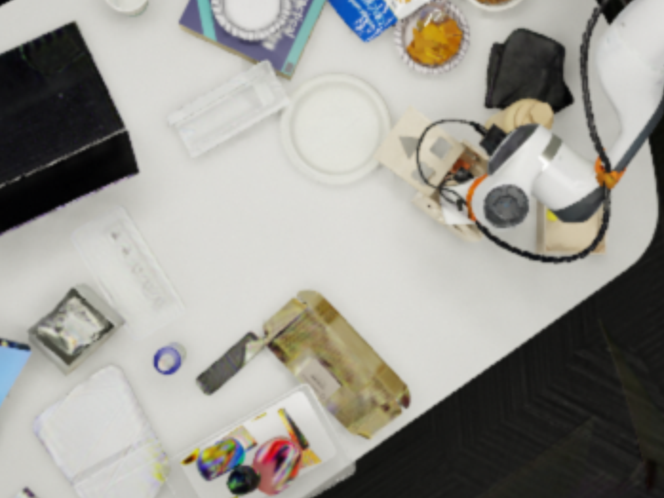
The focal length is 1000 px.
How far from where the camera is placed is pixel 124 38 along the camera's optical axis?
198.8cm

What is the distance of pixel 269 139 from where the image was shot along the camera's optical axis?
2.005 meters

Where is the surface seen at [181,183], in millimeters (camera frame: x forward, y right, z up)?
(1992, -297, 129)

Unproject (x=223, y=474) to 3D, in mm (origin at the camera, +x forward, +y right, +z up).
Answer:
(1943, -212, -441)

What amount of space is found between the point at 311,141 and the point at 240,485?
690 mm

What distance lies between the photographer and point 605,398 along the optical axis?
2.797 meters

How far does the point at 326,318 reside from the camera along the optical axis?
192.7 cm

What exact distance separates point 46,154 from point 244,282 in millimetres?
456

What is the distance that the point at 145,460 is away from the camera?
6.449ft

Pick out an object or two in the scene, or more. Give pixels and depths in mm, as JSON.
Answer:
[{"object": "grey box", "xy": [59, 329], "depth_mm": 1829}, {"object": "white bin lid", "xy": [92, 457], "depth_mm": 1960}]

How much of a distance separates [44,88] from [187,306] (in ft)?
1.659

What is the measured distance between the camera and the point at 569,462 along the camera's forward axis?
9.144 feet

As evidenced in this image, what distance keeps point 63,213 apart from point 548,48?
1.019 metres

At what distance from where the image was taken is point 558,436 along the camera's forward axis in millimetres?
2786

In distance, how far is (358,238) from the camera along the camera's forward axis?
2.014 metres
